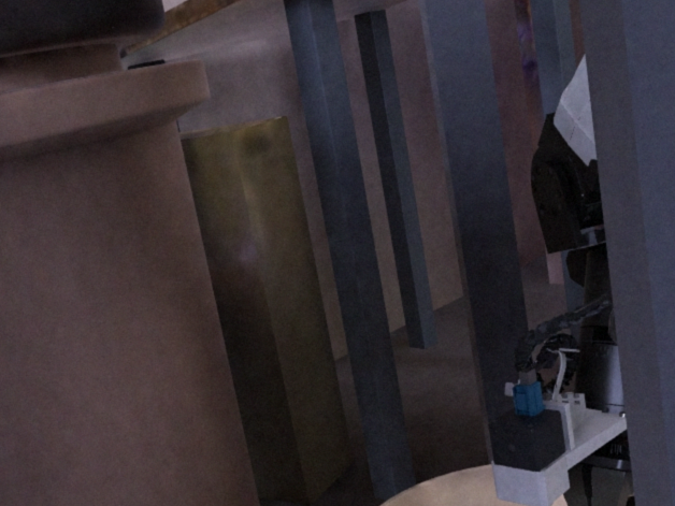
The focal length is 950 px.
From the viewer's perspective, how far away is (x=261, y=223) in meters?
0.920

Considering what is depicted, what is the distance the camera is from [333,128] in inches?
34.06

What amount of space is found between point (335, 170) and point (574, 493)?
40.3 cm

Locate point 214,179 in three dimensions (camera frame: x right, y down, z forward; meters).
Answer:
(-0.119, -0.071, 0.914)

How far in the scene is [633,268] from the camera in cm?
29.4

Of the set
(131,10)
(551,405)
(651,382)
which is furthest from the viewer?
(131,10)

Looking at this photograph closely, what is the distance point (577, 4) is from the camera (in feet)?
6.160

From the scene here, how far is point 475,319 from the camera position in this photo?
0.761 meters

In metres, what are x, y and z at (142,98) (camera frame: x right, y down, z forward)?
(-0.118, -0.094, 0.573)

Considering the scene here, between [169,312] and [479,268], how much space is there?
0.259 metres

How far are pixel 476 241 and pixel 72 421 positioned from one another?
342 millimetres

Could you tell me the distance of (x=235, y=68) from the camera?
50.05 inches

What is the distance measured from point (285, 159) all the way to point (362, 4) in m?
0.342

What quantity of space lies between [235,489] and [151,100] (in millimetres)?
289

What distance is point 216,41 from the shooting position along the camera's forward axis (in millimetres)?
1105

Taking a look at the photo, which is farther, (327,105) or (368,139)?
(368,139)

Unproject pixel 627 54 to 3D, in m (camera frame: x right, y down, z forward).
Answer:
(0.079, -0.054, 0.267)

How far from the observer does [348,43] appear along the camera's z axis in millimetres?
1428

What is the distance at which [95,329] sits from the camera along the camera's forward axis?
22.83 inches

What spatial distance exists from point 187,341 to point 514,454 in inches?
9.60

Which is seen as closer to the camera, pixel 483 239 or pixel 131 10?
pixel 131 10

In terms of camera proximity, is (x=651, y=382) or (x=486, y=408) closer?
(x=651, y=382)

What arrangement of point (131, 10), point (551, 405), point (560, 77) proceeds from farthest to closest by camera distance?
point (560, 77), point (131, 10), point (551, 405)
